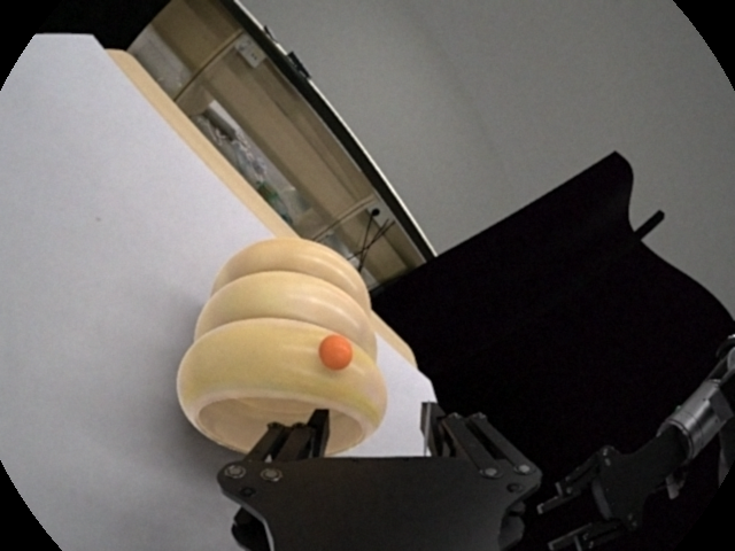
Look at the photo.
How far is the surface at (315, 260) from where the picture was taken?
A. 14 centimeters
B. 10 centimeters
A. 14 centimeters
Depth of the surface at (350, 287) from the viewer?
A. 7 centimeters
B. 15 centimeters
B. 15 centimeters
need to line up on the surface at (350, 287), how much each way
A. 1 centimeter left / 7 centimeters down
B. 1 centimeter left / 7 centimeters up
B. 1 centimeter left / 7 centimeters up
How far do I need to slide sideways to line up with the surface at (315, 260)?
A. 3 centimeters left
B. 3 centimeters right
A. 3 centimeters left
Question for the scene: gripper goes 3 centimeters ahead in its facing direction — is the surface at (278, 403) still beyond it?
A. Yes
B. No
A. Yes
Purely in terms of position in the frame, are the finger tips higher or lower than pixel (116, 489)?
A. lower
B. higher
B. higher
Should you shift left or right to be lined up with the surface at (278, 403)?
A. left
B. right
A. left
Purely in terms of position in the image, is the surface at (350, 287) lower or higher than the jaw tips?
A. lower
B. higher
B. higher
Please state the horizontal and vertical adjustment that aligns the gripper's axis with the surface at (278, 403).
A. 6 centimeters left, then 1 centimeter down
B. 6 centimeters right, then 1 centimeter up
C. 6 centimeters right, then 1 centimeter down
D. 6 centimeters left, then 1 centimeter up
A. 6 centimeters left, then 1 centimeter down
